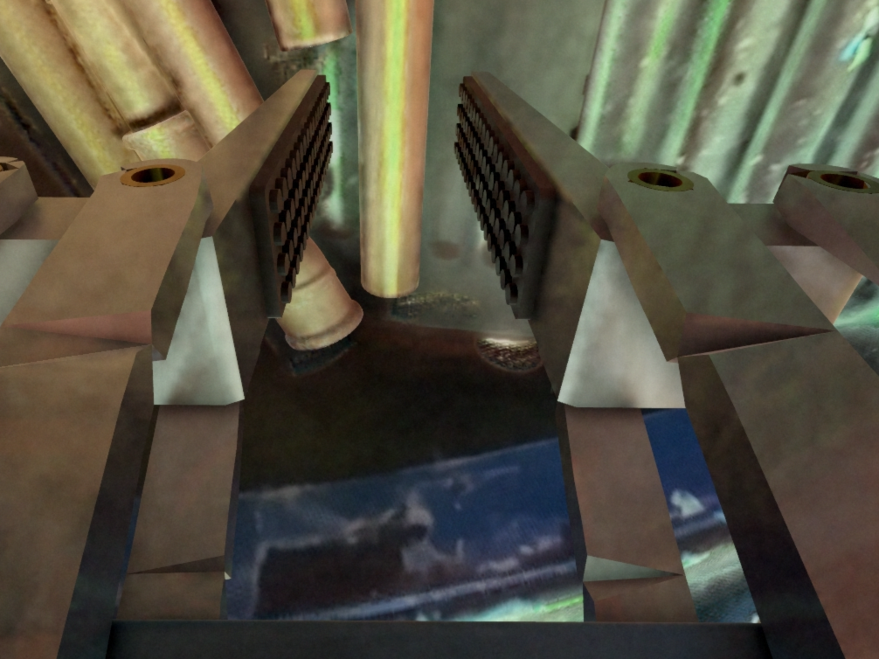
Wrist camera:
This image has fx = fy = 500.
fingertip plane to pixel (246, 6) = 1 in
